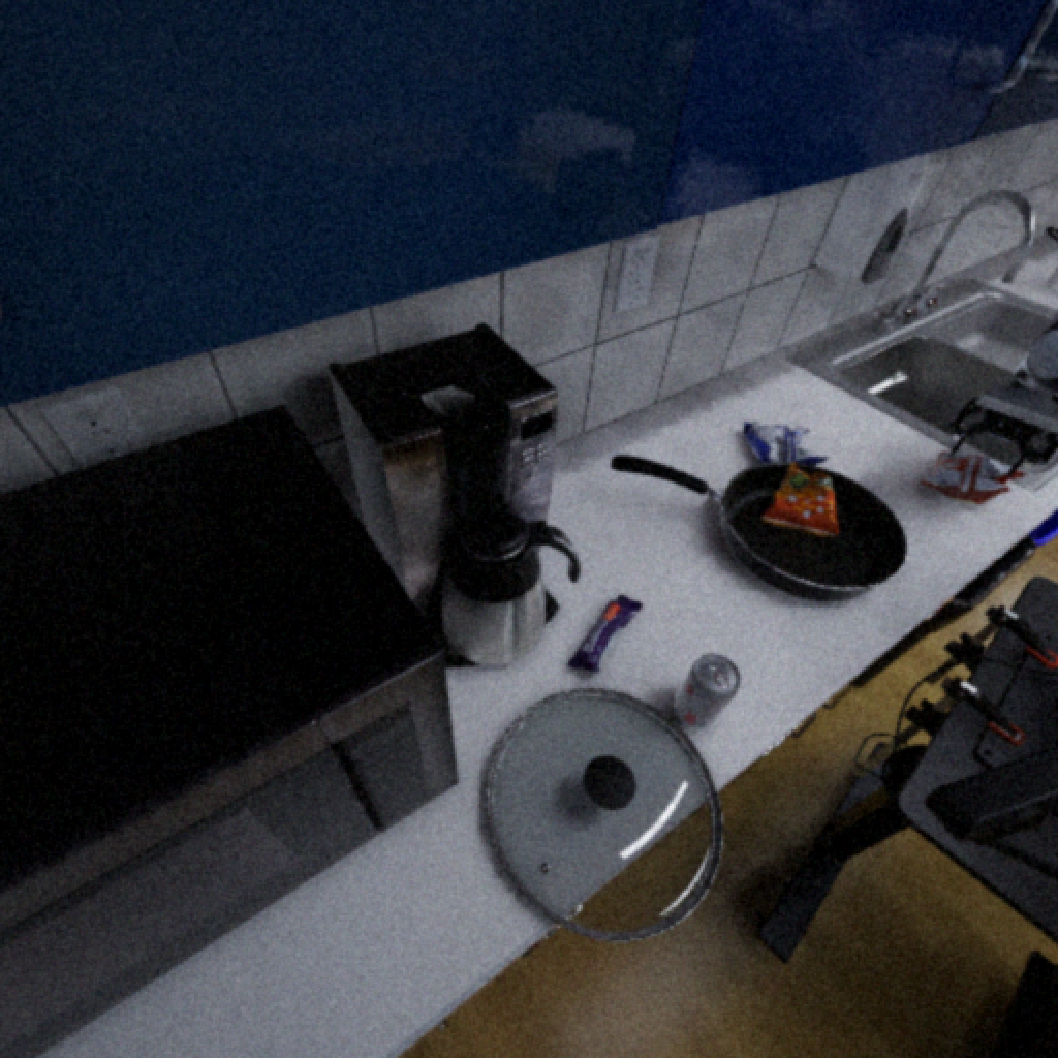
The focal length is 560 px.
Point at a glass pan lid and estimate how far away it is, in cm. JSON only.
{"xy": [571, 821], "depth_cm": 62.8}
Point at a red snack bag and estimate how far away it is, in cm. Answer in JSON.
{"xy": [972, 484], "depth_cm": 99.5}
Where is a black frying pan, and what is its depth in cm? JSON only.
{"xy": [827, 565], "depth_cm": 92.1}
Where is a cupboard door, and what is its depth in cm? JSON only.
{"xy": [831, 85], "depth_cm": 41.5}
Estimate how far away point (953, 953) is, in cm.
126.9
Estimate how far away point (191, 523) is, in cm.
53.1
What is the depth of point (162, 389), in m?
0.644
